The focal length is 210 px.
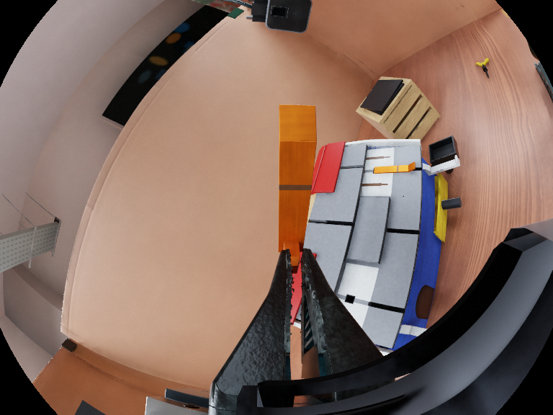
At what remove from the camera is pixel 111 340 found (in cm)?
46.3

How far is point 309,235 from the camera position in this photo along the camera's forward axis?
351 mm

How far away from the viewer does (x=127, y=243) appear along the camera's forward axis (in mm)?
515

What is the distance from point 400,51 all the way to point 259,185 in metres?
0.863

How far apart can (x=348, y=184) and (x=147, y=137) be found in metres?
0.590

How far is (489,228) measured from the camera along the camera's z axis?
0.756 feet

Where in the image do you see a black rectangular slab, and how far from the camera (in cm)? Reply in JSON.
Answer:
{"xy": [373, 101], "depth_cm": 48.1}

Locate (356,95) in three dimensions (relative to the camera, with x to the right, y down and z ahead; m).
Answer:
(0.372, -0.519, 0.818)

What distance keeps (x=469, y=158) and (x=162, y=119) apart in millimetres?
847

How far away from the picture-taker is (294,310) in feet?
0.963

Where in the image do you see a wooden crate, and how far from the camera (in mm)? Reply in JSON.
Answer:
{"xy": [409, 117], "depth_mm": 425}

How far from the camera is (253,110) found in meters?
0.659

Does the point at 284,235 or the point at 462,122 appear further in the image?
the point at 462,122

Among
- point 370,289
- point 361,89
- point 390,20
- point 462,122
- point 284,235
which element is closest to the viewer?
point 284,235

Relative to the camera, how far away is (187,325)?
1.857ft

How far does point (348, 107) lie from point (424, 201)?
65.0 cm

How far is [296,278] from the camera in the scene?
12.59 inches

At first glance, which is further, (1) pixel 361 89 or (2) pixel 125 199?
(1) pixel 361 89

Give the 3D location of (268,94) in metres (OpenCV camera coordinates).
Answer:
(-0.030, -0.412, 0.678)
